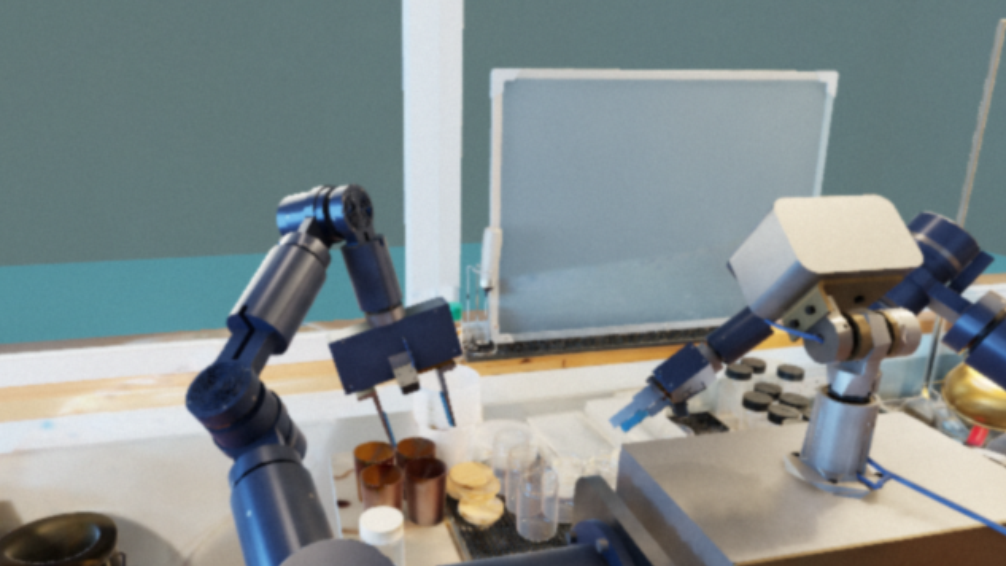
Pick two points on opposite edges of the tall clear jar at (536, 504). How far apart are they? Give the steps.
Physical size ≈ 11.1 cm
Edges: (535, 540), (539, 465)
Apparent size = √((539 - 535)² + (540 - 465)²) = 75 px
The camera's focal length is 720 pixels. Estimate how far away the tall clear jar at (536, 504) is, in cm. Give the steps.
Depth = focal length · physical size / apparent size = 720 · 11.1 / 75 = 106.6 cm
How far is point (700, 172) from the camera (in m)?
1.44
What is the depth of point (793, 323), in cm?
54.7
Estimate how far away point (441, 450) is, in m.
1.24
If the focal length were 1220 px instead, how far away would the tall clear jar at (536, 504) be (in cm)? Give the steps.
Depth = focal length · physical size / apparent size = 1220 · 11.1 / 75 = 180.6 cm
